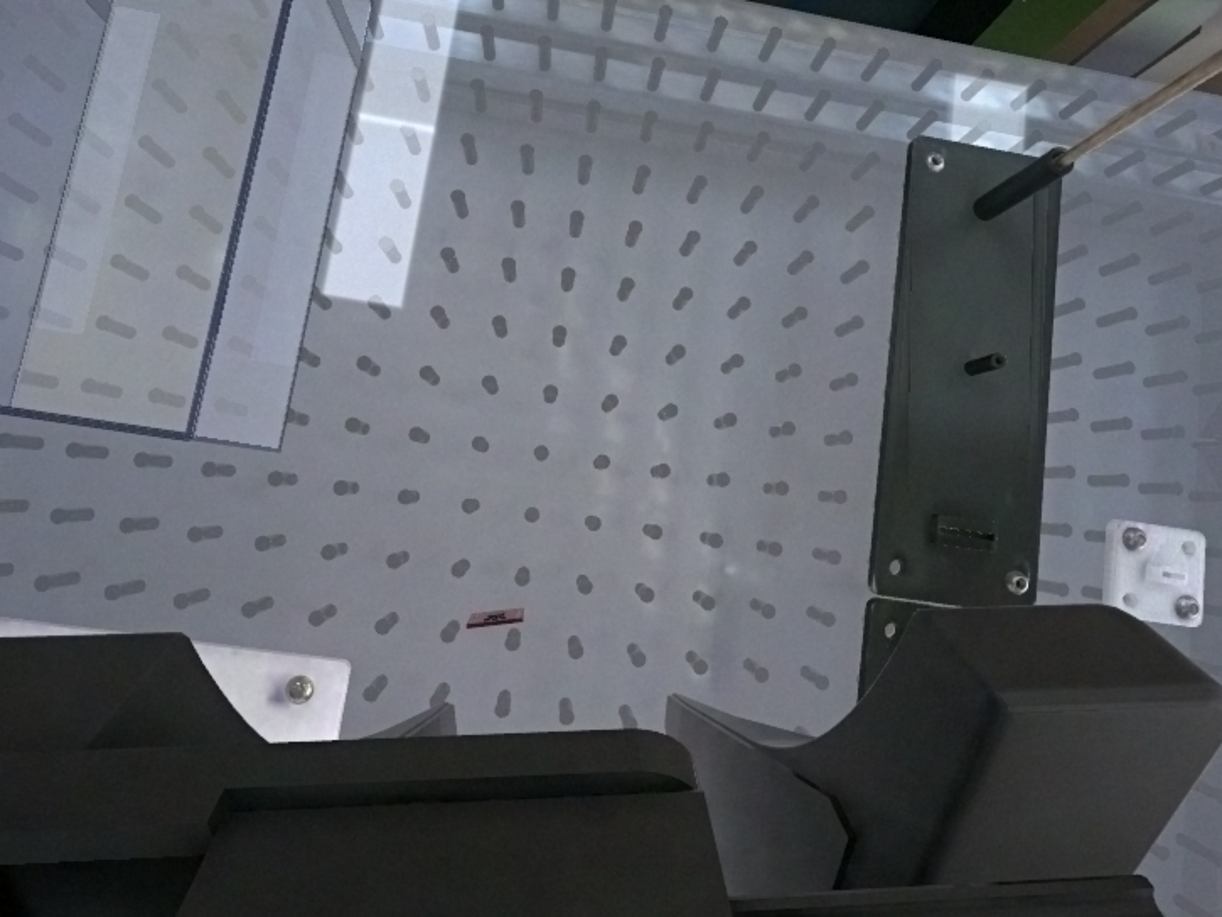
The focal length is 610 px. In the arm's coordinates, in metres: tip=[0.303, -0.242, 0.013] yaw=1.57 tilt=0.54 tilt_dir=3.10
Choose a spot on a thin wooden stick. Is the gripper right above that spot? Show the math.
Thin wooden stick: pixel (1175, 88)
Where the gripper would land: (554, 632)
Gap right in the image ≈ 0.185 m
Gap up in the image ≈ 0.170 m
Image right, in the arm's axes = (cos(yaw), sin(yaw)) = (cos(1.57), sin(1.57)) = (0.001, 1.000)
Image up, in the arm's axes = (-sin(yaw), cos(yaw)) = (-1.000, 0.001)
Move = gap right · image right + gap up · image up = 0.185 · (0.001, 1.000) + 0.170 · (-1.000, 0.001) = (-0.170, 0.185) m
New position = tip + move = (0.303, -0.242) + (-0.170, 0.185) = (0.133, -0.057) m
Distance to move = √((-0.170)² + 0.185²) = 0.251 m
Lined up (within 0.02 m)? 0.251 ≥ 0.02, so no
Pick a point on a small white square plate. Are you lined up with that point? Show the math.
Small white square plate: pixel (1160, 585)
Where the gripper would land: (554, 632)
Gap right in the image ≈ 0.252 m
Gap up in the image ≈ 0.010 m
Image right, in the arm's axes = (cos(yaw), sin(yaw)) = (cos(1.57), sin(1.57)) = (0.001, 1.000)
Image up, in the arm's axes = (-sin(yaw), cos(yaw)) = (-1.000, 0.001)
Move = gap right · image right + gap up · image up = 0.252 · (0.001, 1.000) + 0.010 · (-1.000, 0.001) = (-0.010, 0.252) m
New position = tip + move = (0.303, -0.242) + (-0.010, 0.252) = (0.293, 0.010) m
Distance to move = √((-0.010)² + 0.252²) = 0.252 m
Lined up (within 0.02 m)? 0.252 ≥ 0.02, so no
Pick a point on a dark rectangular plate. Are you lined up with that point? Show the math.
Dark rectangular plate: pixel (943, 450)
Where the gripper would land: (554, 632)
Gap right in the image ≈ 0.162 m
Gap up in the image ≈ 0.068 m
Image right, in the arm's axes = (cos(yaw), sin(yaw)) = (cos(1.57), sin(1.57)) = (0.001, 1.000)
Image up, in the arm's axes = (-sin(yaw), cos(yaw)) = (-1.000, 0.001)
Move = gap right · image right + gap up · image up = 0.162 · (0.001, 1.000) + 0.068 · (-1.000, 0.001) = (-0.068, 0.162) m
New position = tip + move = (0.303, -0.242) + (-0.068, 0.162) = (0.235, -0.080) m
Distance to move = √((-0.068)² + 0.162²) = 0.176 m
Lined up (within 0.02 m)? 0.176 ≥ 0.02, so no
